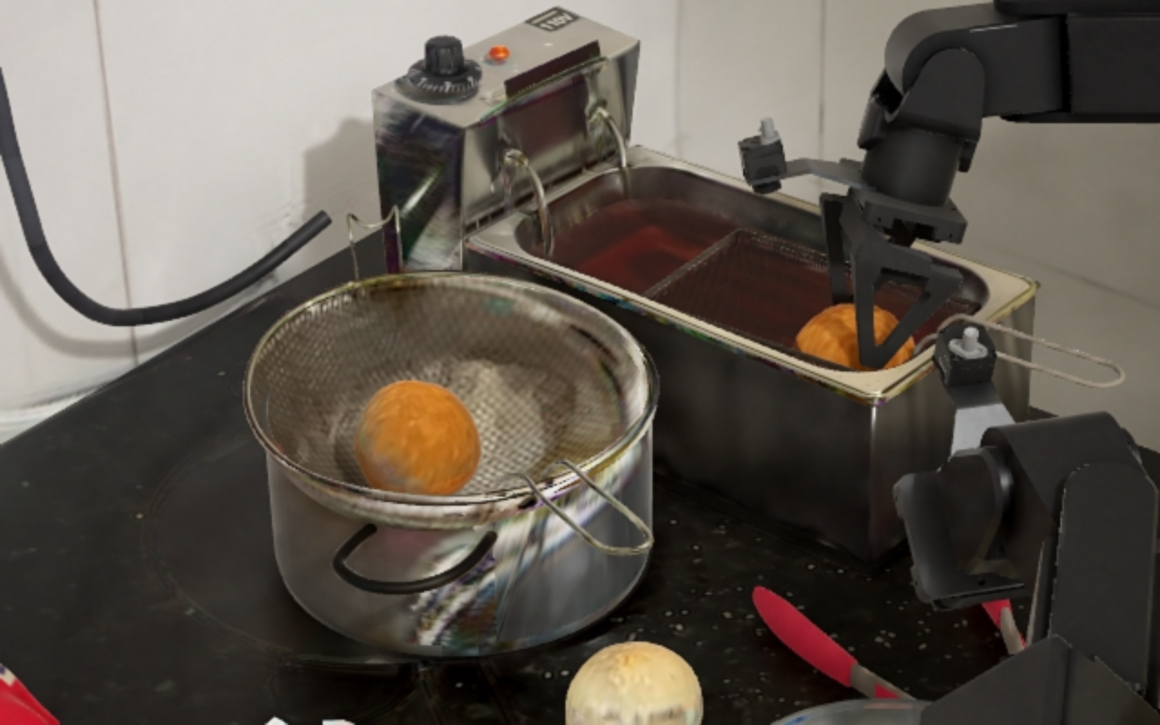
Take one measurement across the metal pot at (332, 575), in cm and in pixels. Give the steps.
True size: about 21.1 cm
Edges: (273, 540), (616, 607)
Size in pixels = sqrt((616 - 273)^2 + (607 - 540)^2) = 349 px
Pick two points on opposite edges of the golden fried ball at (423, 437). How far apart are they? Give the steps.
True size: about 7.6 cm
Edges: (353, 437), (480, 437)
Size in pixels = 480 - 353 = 127 px
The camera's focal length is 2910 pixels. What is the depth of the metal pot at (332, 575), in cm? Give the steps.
Distance from the camera = focal length * true size / size in pixels = 2910 * 21.1 / 349 = 175.9 cm
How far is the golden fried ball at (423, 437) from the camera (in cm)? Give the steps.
Distance from the camera = focal length * true size / size in pixels = 2910 * 7.6 / 127 = 174.1 cm
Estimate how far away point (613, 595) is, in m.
1.746
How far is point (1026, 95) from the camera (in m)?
1.748
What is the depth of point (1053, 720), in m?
1.180
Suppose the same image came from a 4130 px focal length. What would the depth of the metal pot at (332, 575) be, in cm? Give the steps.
Distance from the camera = focal length * true size / size in pixels = 4130 * 21.1 / 349 = 249.7 cm
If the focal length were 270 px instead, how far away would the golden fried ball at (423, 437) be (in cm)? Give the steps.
Distance from the camera = focal length * true size / size in pixels = 270 * 7.6 / 127 = 16.2 cm
